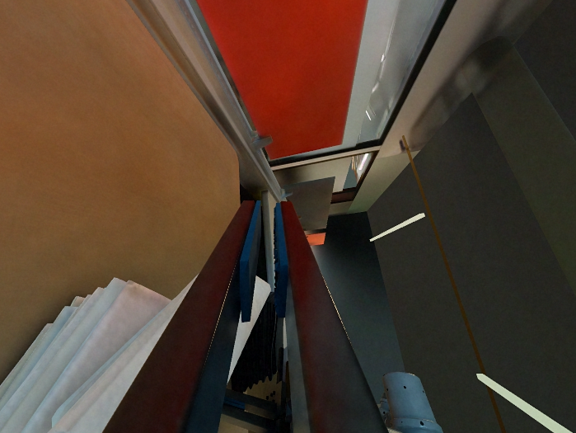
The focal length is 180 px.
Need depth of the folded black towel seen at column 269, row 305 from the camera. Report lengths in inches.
16.2 inches
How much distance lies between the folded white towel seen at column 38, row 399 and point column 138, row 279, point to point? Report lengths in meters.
0.134 meters
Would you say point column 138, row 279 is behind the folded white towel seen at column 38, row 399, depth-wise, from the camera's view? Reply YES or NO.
YES
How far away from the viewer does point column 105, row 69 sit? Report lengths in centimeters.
21.0 centimeters
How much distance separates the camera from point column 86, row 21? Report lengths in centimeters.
19.5 centimeters
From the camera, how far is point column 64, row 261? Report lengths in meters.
0.150 meters
